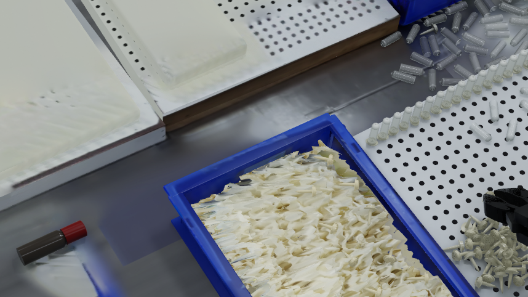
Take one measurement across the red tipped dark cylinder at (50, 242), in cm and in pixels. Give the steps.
Real size ~ 13.3 cm
Edge pixels: (19, 257), (85, 227)
Size in the image = sqrt((85 - 19)**2 + (257 - 227)**2) = 72 px
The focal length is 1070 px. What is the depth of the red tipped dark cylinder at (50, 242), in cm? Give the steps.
Distance = focal length * real size / size in the image = 1070 * 13.3 / 72 = 197.7 cm
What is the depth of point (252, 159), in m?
1.935
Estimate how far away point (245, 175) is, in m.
1.945
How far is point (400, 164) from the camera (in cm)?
198.5
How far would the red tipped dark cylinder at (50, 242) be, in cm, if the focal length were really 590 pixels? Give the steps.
Distance = focal length * real size / size in the image = 590 * 13.3 / 72 = 109.0 cm
